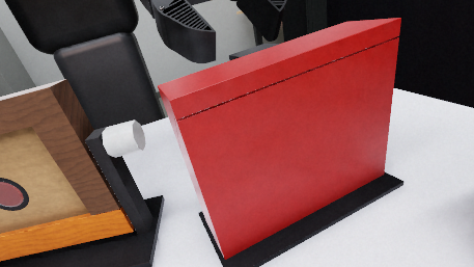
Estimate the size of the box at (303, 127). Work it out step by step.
Actual span ≈ 12.8 cm
Edge pixels: (276, 43), (334, 224)
Apparent span = √((334 − 276)² + (224 − 43)²) = 190 px
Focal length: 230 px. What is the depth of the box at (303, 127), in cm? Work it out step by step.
Distance from the camera = focal length × actual span ÷ apparent span = 230 × 12.8 ÷ 190 = 15.5 cm
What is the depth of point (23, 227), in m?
0.19
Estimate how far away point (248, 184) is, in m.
0.14
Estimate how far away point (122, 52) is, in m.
0.52
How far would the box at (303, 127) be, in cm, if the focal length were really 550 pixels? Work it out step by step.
Distance from the camera = focal length × actual span ÷ apparent span = 550 × 12.8 ÷ 190 = 37.1 cm
